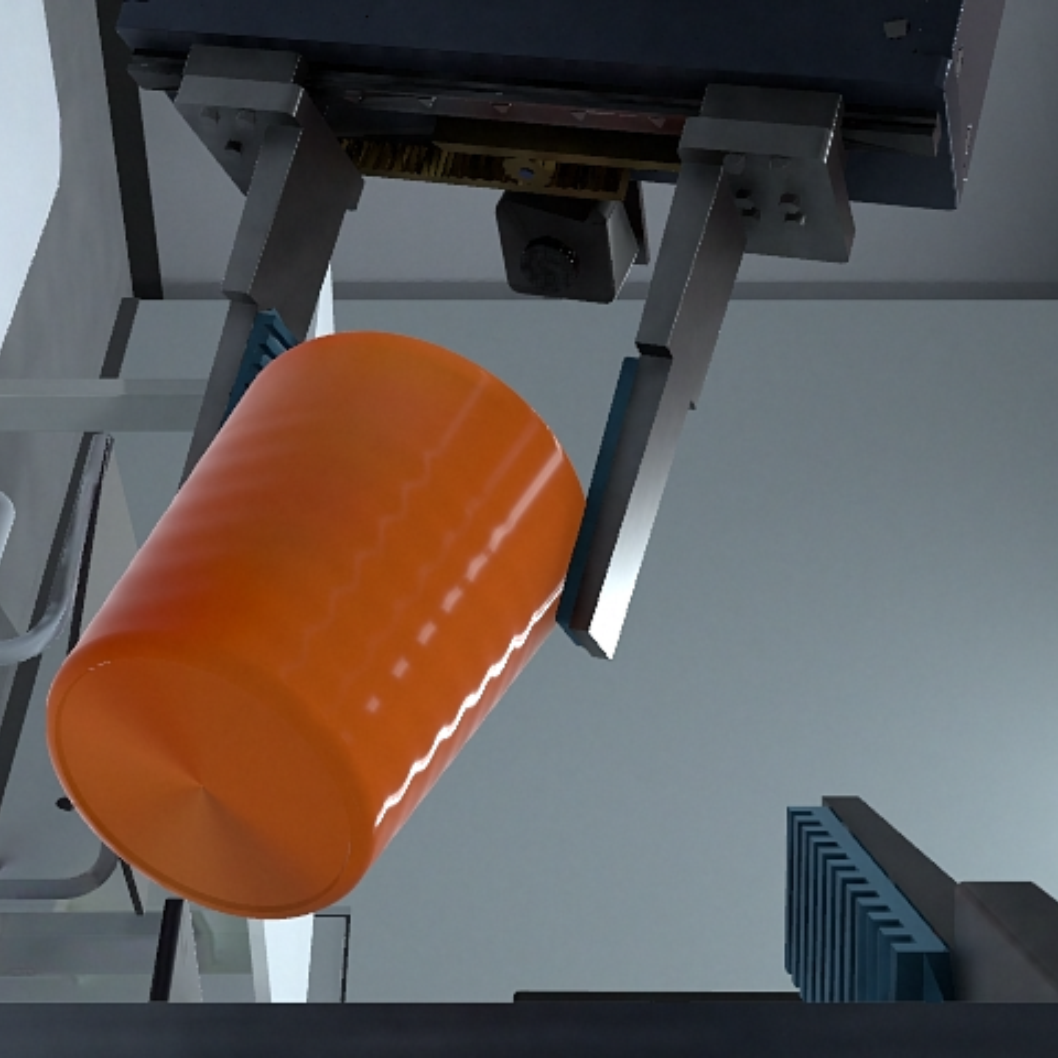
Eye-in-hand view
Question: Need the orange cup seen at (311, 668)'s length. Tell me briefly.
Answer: close to 9.7 cm

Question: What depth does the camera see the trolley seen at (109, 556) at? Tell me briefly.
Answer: I'd estimate 165.7 cm.

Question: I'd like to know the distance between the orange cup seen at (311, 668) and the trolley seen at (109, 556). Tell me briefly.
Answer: Just about 141.5 cm.

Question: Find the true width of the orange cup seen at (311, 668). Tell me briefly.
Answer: About 5.9 cm across.

